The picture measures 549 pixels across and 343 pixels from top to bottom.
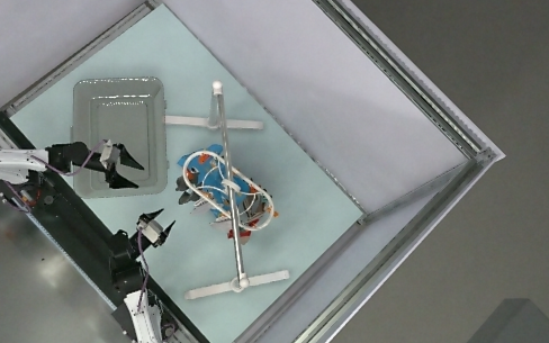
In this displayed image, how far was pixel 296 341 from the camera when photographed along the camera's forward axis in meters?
1.216

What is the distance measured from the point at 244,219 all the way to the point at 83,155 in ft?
2.094

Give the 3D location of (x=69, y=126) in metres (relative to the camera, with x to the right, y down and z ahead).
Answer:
(-0.729, -0.161, 2.258)

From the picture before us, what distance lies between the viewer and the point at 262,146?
232.0 centimetres

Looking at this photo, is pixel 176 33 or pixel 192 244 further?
pixel 176 33

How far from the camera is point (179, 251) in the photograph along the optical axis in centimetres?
221.1

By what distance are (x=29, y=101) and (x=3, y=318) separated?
0.755 metres

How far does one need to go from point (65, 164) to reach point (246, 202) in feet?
2.000

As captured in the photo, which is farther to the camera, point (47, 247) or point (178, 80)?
point (178, 80)

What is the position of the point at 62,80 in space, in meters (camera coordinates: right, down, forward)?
(-0.766, -0.330, 2.289)

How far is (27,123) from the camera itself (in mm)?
2244

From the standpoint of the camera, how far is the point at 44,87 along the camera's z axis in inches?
90.79

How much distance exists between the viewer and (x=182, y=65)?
2.350 m

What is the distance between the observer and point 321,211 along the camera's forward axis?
229.5 cm

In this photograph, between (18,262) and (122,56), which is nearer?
(18,262)

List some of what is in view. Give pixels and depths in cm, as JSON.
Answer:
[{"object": "white hanger", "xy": [234, 170], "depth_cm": 188.9}]

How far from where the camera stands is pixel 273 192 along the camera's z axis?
2290 mm

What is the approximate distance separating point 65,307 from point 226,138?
2.774ft
